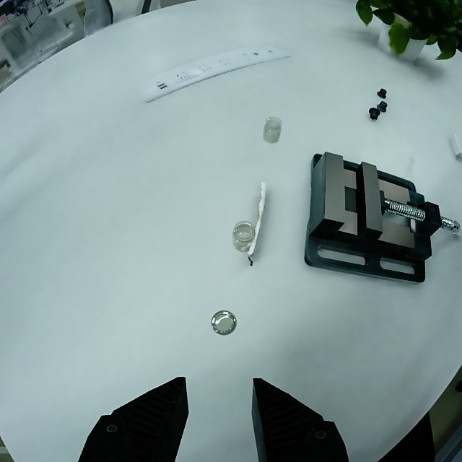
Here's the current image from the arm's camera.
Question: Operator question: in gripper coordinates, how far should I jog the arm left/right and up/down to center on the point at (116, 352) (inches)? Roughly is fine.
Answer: Move 4 inches left and 1 inch down.

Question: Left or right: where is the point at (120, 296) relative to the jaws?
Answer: left

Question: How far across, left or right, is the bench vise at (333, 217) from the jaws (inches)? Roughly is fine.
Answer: Estimate: 4 inches right.

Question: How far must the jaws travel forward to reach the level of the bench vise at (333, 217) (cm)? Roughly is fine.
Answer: 8 centimetres in the pointing direction.

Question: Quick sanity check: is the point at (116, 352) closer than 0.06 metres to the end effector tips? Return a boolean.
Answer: false

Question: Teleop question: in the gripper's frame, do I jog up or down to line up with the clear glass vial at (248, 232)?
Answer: The gripper should go up.

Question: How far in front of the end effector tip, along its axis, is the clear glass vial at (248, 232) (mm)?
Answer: It's 119 millimetres.

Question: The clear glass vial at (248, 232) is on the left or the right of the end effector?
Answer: For the clear glass vial at (248, 232), it's right.

